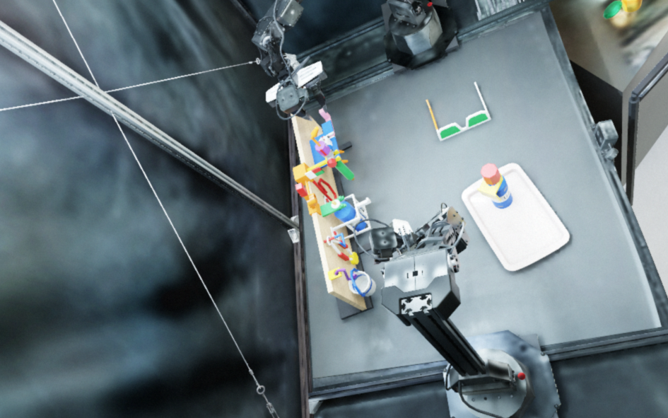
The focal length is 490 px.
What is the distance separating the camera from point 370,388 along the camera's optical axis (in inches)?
41.67

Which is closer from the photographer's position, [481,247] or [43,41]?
[43,41]

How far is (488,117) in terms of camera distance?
1186 millimetres

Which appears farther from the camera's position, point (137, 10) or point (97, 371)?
point (137, 10)

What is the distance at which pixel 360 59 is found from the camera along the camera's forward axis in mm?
1487

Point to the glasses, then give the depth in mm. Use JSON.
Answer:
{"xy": [478, 119], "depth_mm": 1190}

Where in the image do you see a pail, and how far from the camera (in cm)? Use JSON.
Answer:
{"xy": [367, 283], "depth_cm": 113.0}

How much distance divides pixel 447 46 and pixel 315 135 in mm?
516

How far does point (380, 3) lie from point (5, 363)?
1347 millimetres

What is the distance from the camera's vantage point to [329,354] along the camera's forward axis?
1154 millimetres

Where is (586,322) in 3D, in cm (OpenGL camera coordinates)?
(48.1, -21.7, -92.9)

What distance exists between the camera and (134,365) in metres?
0.748

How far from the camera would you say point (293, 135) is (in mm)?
1466

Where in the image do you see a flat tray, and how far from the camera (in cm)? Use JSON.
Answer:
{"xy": [526, 229], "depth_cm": 104.8}

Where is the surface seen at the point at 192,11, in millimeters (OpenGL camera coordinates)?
(-338, 472, -1195)

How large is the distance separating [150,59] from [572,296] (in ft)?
3.141

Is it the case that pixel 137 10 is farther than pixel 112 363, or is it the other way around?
pixel 137 10

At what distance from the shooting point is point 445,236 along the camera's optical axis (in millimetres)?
777

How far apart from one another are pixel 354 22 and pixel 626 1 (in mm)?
751

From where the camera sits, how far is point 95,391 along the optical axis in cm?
67.8
